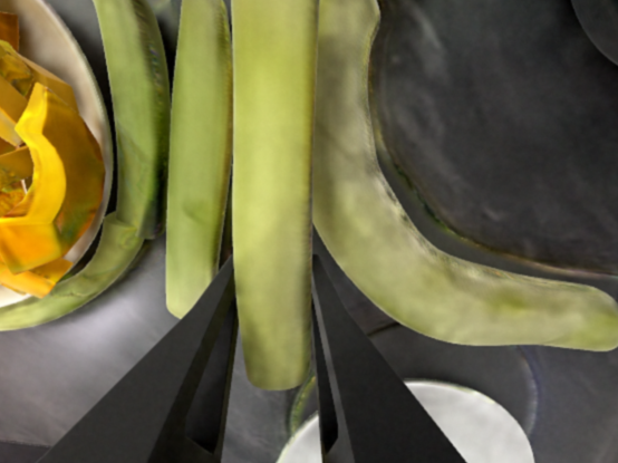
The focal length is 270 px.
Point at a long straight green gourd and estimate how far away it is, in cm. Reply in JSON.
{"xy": [282, 57], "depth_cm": 8.2}
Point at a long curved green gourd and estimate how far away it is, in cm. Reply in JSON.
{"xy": [544, 316], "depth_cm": 16.3}
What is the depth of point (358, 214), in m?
0.14
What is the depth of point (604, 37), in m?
0.15
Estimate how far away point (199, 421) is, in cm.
8.9
